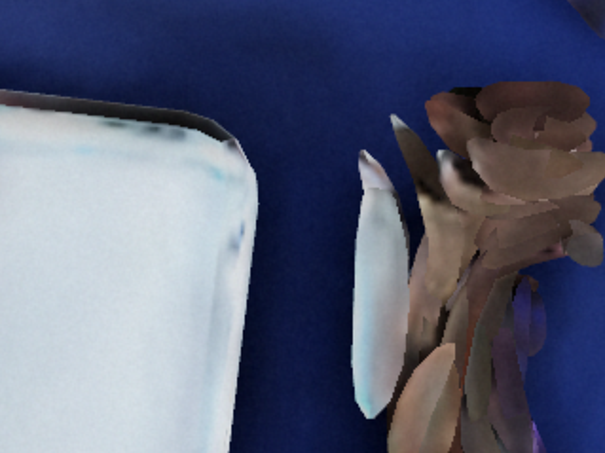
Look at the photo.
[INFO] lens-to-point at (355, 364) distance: 16.2 cm
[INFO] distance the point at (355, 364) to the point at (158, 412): 2.3 cm
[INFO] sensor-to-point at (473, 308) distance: 17.2 cm
